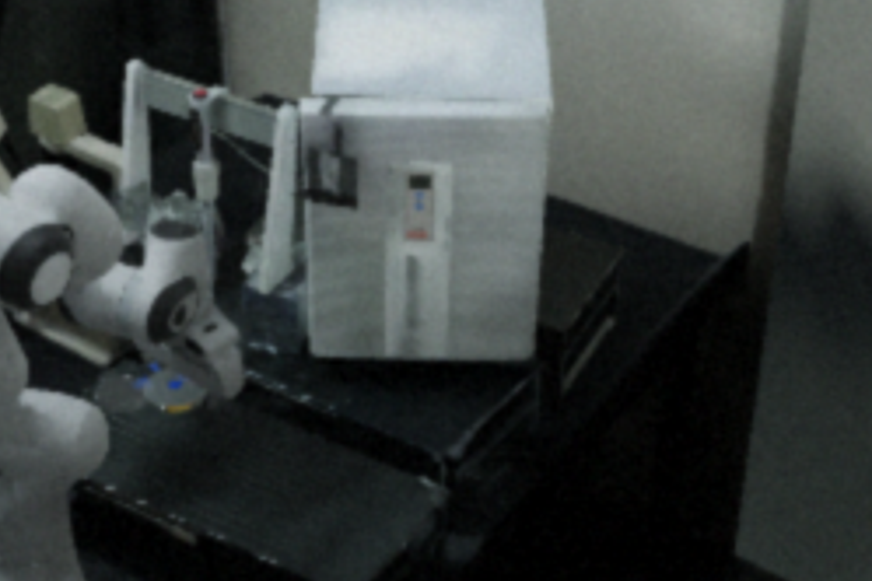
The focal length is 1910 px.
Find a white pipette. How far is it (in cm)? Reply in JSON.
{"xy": [204, 103], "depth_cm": 280.9}
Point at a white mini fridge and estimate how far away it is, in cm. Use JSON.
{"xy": [457, 281], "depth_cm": 282.2}
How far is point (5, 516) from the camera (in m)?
2.508
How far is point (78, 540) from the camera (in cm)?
285.4
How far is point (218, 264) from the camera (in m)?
3.149
